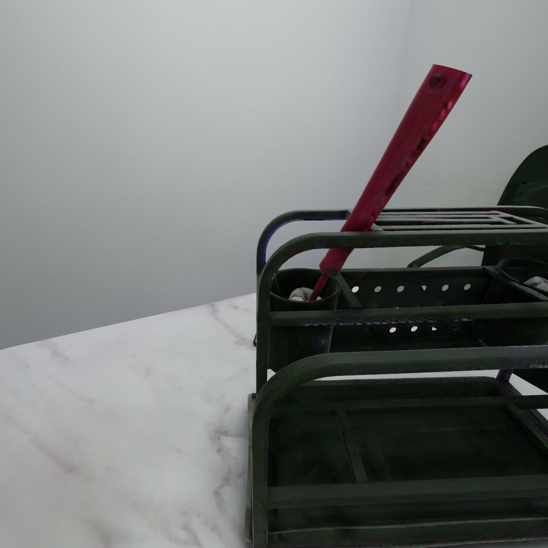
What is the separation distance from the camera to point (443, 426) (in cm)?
36.0

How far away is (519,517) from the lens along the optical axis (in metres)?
0.273

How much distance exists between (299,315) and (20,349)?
51.0 centimetres

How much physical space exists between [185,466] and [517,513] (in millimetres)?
323

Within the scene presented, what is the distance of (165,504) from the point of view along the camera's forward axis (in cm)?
28.5

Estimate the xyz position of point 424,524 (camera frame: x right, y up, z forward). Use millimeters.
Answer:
(132, -219, 260)

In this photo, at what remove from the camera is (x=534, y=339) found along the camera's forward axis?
30.5cm

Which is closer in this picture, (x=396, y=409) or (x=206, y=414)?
(x=396, y=409)

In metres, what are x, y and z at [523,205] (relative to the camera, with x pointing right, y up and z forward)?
(0.836, 0.230, 0.996)

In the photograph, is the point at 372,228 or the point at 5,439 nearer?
the point at 372,228

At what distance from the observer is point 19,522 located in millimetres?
270

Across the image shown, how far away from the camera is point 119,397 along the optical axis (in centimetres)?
40.2

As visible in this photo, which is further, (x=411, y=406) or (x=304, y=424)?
(x=304, y=424)

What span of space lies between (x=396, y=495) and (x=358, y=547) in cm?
6.7

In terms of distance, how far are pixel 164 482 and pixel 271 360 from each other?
0.544ft

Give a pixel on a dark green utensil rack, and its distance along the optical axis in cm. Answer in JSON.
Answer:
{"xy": [363, 460], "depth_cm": 32.0}

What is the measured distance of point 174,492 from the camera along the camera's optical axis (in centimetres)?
29.6

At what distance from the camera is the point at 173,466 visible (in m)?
0.318
